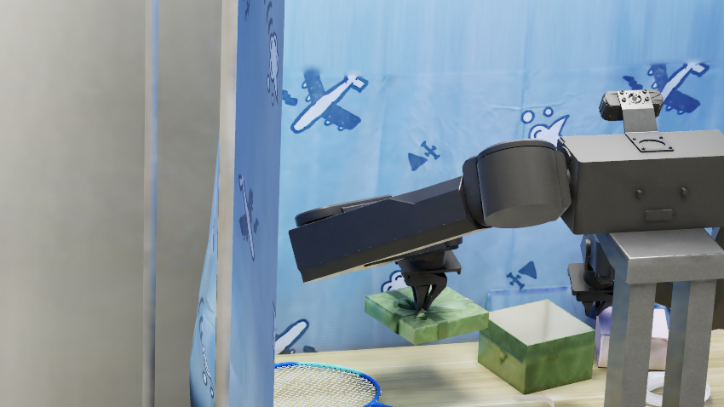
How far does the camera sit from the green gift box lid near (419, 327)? Roughly 4.31 m.
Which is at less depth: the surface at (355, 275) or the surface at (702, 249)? Looks like the surface at (702, 249).
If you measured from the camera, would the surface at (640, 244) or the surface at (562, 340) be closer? That's the surface at (640, 244).
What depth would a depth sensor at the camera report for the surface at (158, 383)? Its depth is about 4.86 m.
